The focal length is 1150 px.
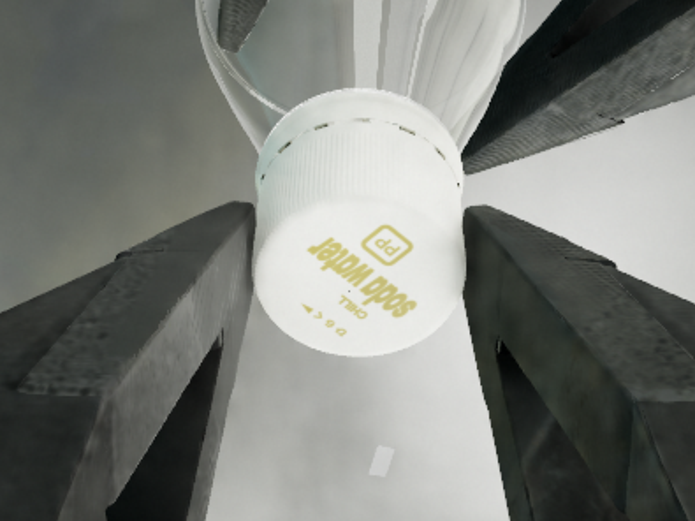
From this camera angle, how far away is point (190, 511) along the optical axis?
0.423 feet

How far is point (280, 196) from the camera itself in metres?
0.156

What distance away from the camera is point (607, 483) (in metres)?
0.097

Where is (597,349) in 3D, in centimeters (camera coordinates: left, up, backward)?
(-2.2, -0.8, -10.2)

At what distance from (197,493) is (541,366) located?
0.043 meters

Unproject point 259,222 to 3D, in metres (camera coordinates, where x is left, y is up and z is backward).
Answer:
(0.012, 0.005, -0.159)

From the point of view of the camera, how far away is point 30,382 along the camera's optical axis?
0.305 feet

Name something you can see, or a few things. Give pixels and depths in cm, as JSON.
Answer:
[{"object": "white bottle cap", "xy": [366, 259], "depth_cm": 15.5}]

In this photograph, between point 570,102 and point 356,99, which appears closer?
point 356,99

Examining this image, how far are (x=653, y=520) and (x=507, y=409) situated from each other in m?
0.051

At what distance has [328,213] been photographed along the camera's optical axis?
0.151 m

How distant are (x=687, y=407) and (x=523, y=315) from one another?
3.8 cm

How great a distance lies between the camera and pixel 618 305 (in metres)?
0.115

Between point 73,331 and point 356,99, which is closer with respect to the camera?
point 73,331

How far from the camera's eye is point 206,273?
13.0 centimetres

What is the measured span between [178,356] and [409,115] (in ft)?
0.210

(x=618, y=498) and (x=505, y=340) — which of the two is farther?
(x=505, y=340)

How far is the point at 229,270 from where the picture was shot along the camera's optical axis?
0.144 metres
